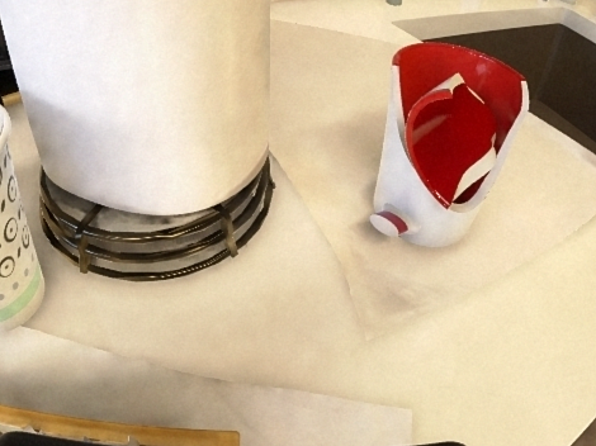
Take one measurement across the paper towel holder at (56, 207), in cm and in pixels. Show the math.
Real span ≈ 14.6 cm
Edges: (42, 225), (266, 216)
Span in pixels = sqrt((266 - 42)^2 + (225 - 216)^2) = 224 px
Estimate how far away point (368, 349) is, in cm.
23.5
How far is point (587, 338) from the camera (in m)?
0.225
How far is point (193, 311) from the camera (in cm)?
25.5
